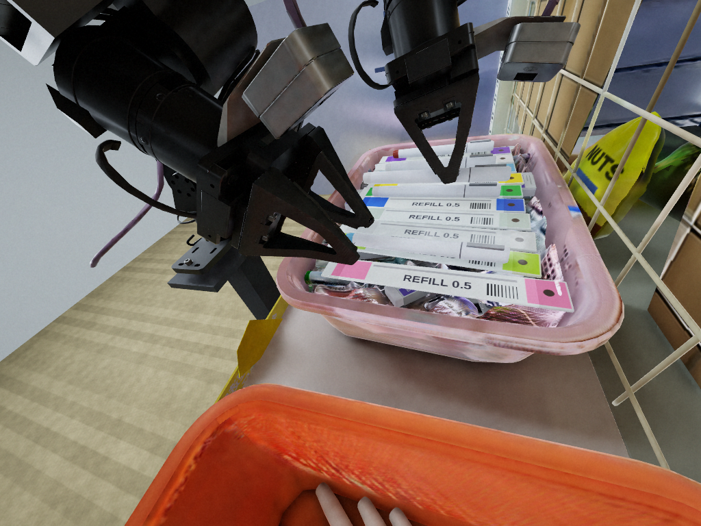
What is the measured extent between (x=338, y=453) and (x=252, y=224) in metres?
0.146

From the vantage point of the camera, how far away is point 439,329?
164mm

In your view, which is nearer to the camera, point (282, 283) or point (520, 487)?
point (520, 487)

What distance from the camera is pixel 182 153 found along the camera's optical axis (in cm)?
15.4

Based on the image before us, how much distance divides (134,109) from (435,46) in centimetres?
20.2

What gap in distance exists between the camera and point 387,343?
0.260 m

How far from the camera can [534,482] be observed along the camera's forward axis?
0.345 feet

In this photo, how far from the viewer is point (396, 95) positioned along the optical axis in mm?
240

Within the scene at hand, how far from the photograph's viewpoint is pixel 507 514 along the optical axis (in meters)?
0.127

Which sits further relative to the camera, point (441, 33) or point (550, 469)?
point (441, 33)

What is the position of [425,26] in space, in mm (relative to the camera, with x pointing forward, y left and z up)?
(200, -59, 187)

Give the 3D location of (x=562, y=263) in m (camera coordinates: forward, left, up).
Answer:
(0.201, -0.169, 0.000)

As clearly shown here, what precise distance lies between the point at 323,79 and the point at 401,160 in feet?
1.038

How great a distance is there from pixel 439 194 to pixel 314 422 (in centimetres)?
25.0

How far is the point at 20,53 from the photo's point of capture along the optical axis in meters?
0.151

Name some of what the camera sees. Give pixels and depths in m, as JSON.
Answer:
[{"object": "long flat white box", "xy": [513, 287], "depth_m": 0.180}, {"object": "long flat packet", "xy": [521, 266], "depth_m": 0.193}, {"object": "white marker", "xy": [428, 245], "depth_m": 0.214}]

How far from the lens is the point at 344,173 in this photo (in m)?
0.193

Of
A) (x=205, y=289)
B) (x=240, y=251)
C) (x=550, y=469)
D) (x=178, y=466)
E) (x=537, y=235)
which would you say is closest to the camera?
(x=550, y=469)
